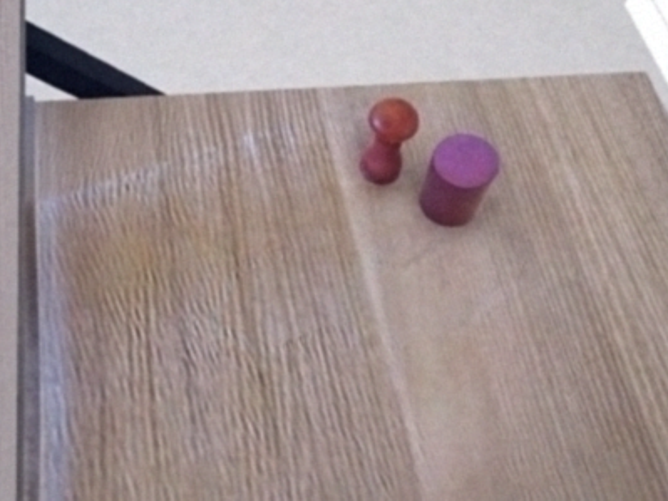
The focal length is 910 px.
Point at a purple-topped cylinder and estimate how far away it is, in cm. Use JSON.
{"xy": [462, 170], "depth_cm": 50.4}
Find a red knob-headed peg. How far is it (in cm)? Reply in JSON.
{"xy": [399, 128], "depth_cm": 49.8}
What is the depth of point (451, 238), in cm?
52.3
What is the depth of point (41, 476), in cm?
41.0
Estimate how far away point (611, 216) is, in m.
0.551
